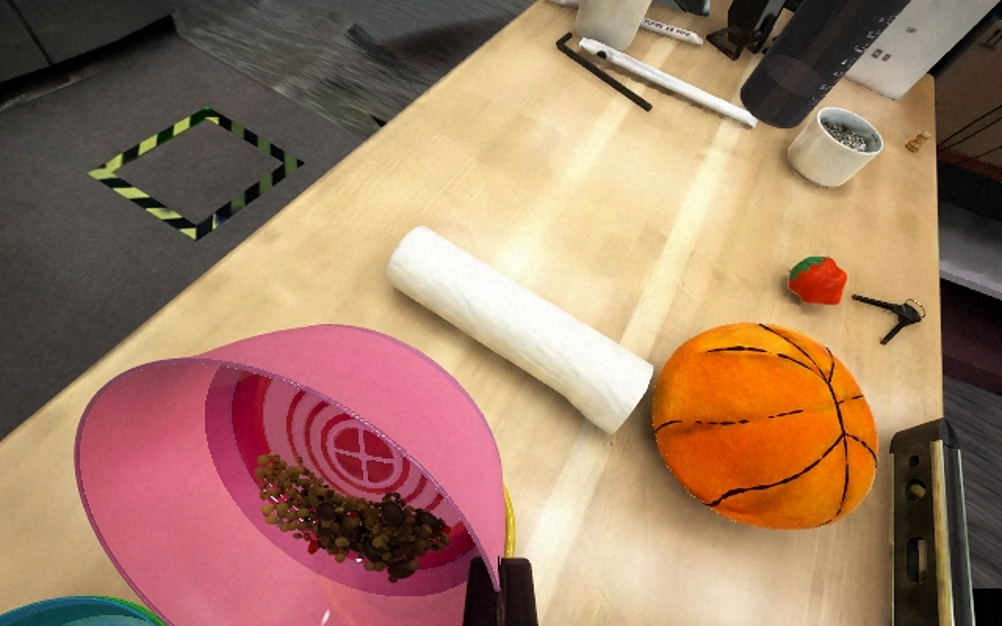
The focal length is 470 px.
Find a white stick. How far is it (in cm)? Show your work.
Position in the image: (633, 64)
Edge pixels: (580, 41), (756, 122)
Apparent span = √((756 − 580)² + (122 − 41)²) = 194 px
Physical span ≈ 24.5 cm
Distance = focal length × physical span ÷ apparent span = 470 × 24.5 ÷ 194 = 59.4 cm
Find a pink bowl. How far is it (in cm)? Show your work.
Position in the image: (162, 437)
Edge pixels: (75, 474), (502, 474)
Apparent span = 502 − 75 = 427 px
Physical span ≈ 11.5 cm
Distance = focal length × physical span ÷ apparent span = 470 × 11.5 ÷ 427 = 12.7 cm
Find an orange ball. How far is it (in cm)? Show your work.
Position in the image: (758, 423)
Edge pixels: (765, 324), (765, 527)
Apparent span = 527 − 324 = 203 px
Physical span ≈ 12.4 cm
Distance = focal length × physical span ÷ apparent span = 470 × 12.4 ÷ 203 = 28.7 cm
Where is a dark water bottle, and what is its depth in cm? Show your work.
Position in the image: (808, 57)
Edge pixels: (789, 19), (846, 71)
Apparent span = √((846 − 789)² + (71 − 19)²) = 77 px
Physical span ≈ 9.0 cm
Distance = focal length × physical span ÷ apparent span = 470 × 9.0 ÷ 77 = 54.9 cm
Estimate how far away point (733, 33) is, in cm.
66.0
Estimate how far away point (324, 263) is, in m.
0.38
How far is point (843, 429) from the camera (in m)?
0.27
